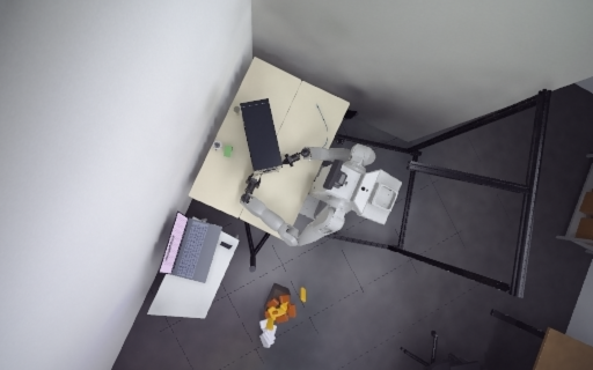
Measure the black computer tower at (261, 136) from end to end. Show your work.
Actual size ≈ 49.1 cm
Edges: (253, 100), (269, 173)
Apparent size = √((269 − 253)² + (173 − 100)²) = 75 px
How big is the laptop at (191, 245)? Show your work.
Actual size ≈ 45.2 cm
Edges: (181, 277), (199, 221)
Apparent size = √((199 − 181)² + (277 − 221)²) = 59 px
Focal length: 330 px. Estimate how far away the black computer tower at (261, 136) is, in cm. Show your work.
Distance = focal length × actual size ÷ apparent size = 330 × 49.1 ÷ 75 = 216.0 cm
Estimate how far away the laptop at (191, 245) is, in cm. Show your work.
Distance = focal length × actual size ÷ apparent size = 330 × 45.2 ÷ 59 = 252.8 cm
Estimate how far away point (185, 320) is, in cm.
314.1
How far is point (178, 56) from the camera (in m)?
1.397
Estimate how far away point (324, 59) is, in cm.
245.9
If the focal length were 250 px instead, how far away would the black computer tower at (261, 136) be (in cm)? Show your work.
Distance = focal length × actual size ÷ apparent size = 250 × 49.1 ÷ 75 = 163.7 cm
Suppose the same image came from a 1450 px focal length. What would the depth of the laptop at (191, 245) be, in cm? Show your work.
Distance = focal length × actual size ÷ apparent size = 1450 × 45.2 ÷ 59 = 1110.8 cm
